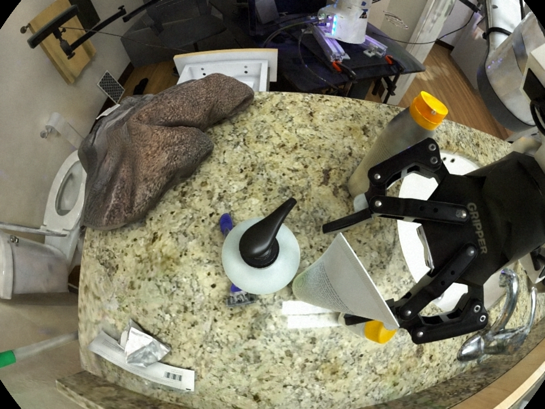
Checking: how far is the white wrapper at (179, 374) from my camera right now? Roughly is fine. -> About 0.22 m.
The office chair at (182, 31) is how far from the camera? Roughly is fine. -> About 1.09 m.
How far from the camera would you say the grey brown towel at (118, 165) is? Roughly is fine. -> About 0.28 m.
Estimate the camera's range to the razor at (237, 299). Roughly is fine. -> About 0.26 m.
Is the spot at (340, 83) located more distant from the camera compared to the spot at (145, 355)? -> Yes.
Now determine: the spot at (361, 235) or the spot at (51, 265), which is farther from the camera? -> The spot at (51, 265).
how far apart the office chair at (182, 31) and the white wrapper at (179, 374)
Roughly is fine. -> About 1.70 m.
